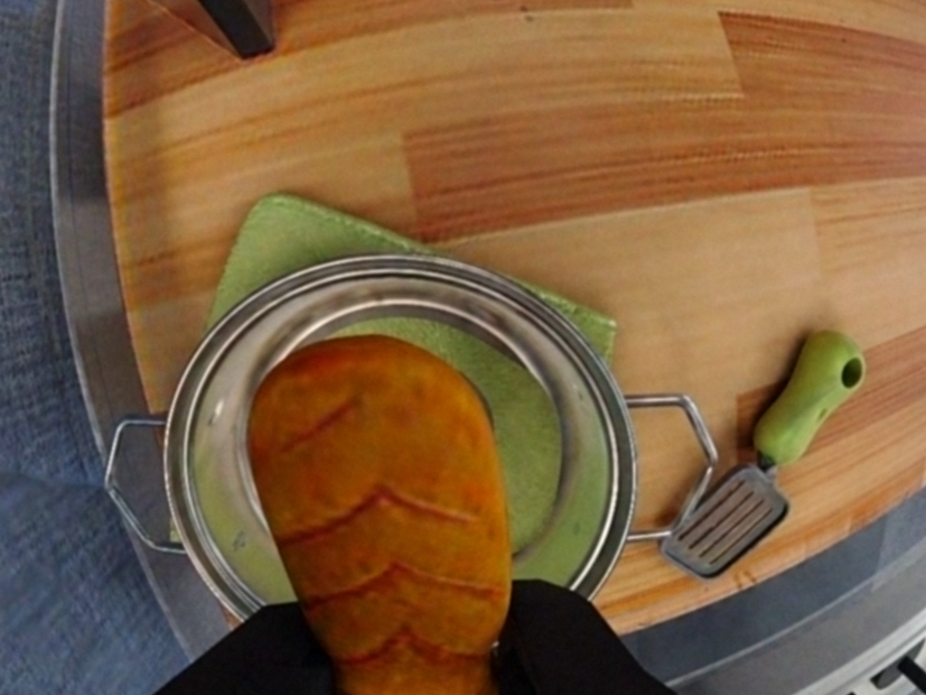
Operator: For alignment with the silver metal pot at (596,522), how should the TCP move across and up or down in its own frame?
[a] right 1.5 in; up 0.3 in [b] left 1.5 in; up 0.3 in
Robot: [a]
Operator: How far ahead of the fingertips is the silver metal pot, measured along the gripper's pointing direction?
[a] 1.4 in [b] 2.5 in
Robot: [a]
Operator: What's the sideways correction so the jaws line up with the spatula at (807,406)?
[a] left 4.4 in [b] right 4.4 in
Robot: [b]
Operator: How far away from the viewer does the spatula sit?
[a] 4.5 in [b] 6.7 in
Robot: [a]
